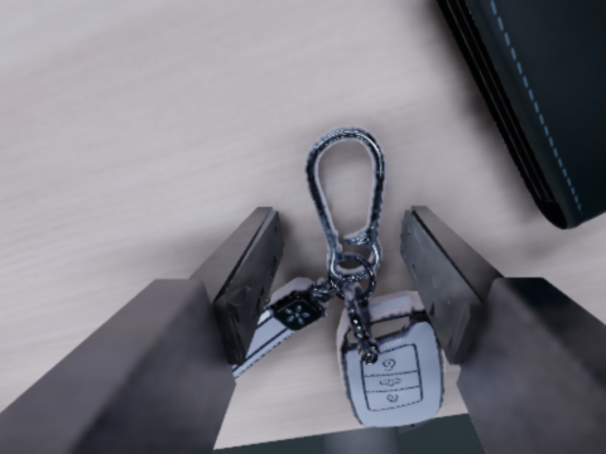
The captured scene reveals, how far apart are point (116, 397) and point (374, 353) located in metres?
0.061

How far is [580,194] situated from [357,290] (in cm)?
6.3

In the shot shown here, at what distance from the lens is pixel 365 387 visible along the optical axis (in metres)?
0.089

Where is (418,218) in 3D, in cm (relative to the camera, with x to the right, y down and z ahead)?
(3.2, -0.2, 6.1)

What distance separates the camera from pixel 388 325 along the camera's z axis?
0.081 metres

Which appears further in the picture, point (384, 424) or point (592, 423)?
point (384, 424)

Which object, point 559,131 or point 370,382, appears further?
point 370,382

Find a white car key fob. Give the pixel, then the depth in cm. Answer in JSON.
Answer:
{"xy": [405, 344], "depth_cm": 7.6}

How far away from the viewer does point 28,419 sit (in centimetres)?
2.2

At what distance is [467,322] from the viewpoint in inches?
1.34

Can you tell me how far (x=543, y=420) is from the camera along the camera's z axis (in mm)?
22

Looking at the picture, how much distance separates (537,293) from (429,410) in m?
0.098

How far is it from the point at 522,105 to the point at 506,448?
5.6 cm

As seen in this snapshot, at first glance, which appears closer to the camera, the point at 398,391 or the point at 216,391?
the point at 216,391

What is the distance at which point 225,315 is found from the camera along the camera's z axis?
0.131 feet

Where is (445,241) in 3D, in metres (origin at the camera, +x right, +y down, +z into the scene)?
(0.032, 0.003, 0.049)

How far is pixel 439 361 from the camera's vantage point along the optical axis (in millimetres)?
80

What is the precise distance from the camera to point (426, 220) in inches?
2.30
